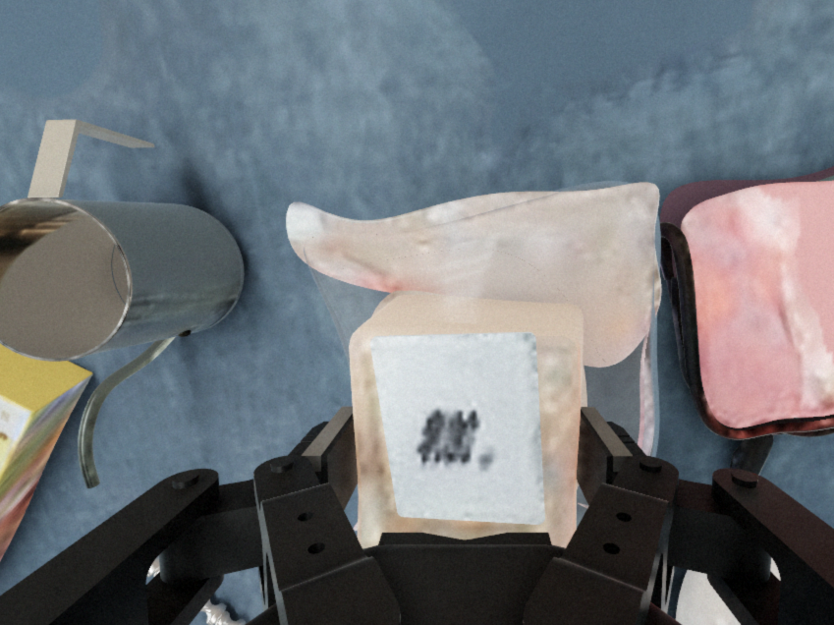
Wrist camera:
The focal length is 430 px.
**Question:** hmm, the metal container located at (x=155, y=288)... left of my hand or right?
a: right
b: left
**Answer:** b

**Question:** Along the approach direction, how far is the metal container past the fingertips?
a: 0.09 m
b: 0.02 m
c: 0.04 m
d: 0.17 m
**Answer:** c

